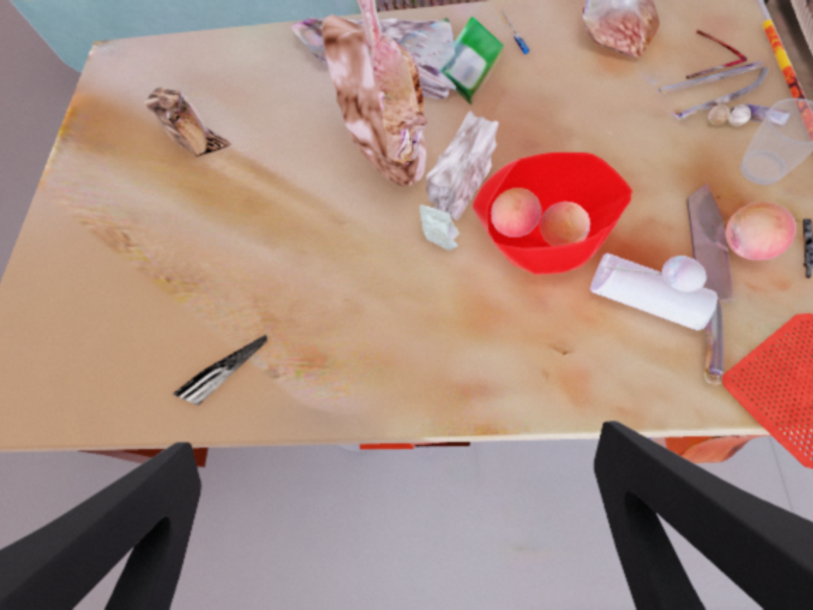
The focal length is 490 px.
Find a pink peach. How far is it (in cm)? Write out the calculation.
Position in the image: (744, 237)
Edges: (760, 202), (760, 259)
Size in the image = 259 − 202 = 57 px
Physical size ≈ 7.1 cm
Distance = focal length × physical size ÷ size in the image = 490 × 7.1 ÷ 57 = 61.0 cm
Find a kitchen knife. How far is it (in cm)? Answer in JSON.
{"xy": [710, 216], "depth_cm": 68.4}
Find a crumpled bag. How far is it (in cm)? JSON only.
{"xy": [474, 146], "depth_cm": 67.8}
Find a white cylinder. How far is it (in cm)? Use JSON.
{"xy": [690, 298], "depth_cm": 59.3}
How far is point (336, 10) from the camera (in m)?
1.325
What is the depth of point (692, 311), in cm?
59.3
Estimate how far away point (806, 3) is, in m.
1.264
